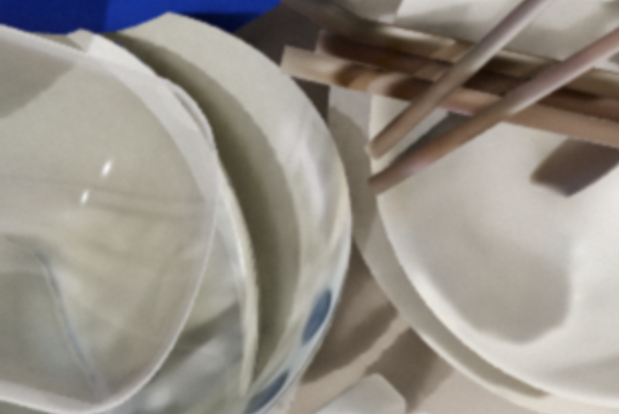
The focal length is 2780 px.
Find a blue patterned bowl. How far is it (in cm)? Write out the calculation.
Location: (246, 261)
Endpoints: (227, 173), (254, 373)
Apparent span = sqrt((254 - 227)^2 + (373 - 173)^2) = 202 px
True span: about 6.6 cm
Distance from the camera = focal length * true span / apparent span = 2780 * 6.6 / 202 = 90.8 cm
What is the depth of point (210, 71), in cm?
92.3
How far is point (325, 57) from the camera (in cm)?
88.2
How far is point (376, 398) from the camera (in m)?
0.887
